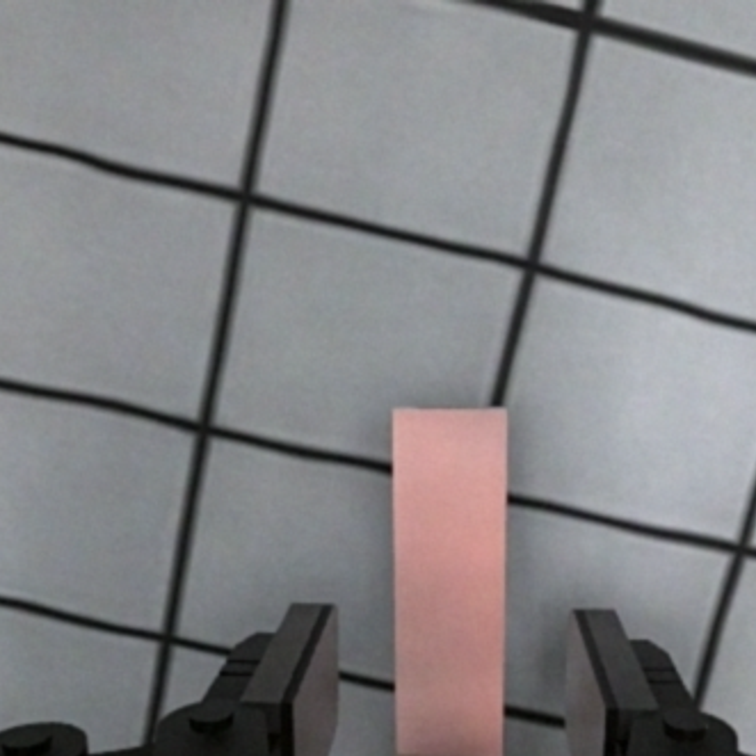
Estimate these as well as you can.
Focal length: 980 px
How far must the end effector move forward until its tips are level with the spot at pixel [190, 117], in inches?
approx. 0.7 in
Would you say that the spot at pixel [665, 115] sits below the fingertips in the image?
no
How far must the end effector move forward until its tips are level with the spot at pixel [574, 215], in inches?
approx. 0.7 in
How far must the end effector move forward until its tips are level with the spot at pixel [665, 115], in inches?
approx. 0.7 in
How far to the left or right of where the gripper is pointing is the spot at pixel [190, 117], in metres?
0.040 m left
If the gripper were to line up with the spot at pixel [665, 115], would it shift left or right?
right
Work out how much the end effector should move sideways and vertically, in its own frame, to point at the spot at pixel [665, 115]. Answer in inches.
1.3 in right / 3.4 in up
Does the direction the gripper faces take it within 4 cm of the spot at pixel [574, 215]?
no
